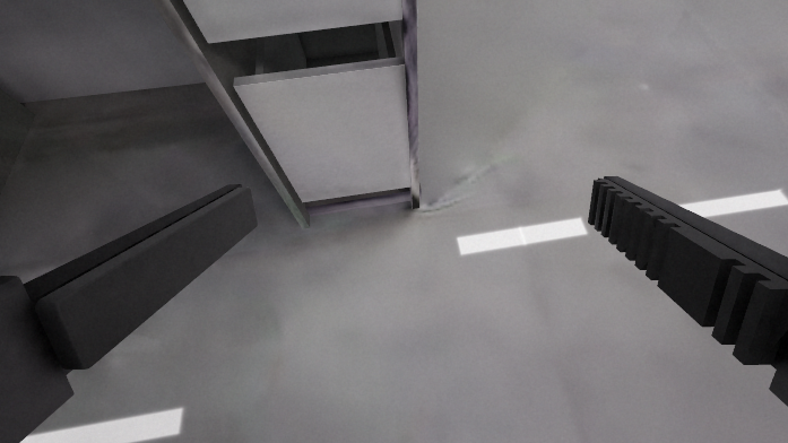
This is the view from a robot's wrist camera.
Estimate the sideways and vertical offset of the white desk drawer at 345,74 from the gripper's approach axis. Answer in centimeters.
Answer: Left 9.8 centimeters; up 3.8 centimeters.
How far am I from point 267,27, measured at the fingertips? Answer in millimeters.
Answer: 348 millimeters.
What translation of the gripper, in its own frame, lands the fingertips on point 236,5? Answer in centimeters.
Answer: Left 17.7 centimeters; up 9.6 centimeters; forward 28.0 centimeters.
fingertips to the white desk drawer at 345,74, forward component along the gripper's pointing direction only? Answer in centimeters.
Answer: 35.6 centimeters.
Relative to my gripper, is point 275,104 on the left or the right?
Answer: Left.
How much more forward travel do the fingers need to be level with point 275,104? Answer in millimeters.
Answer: 362 millimeters.
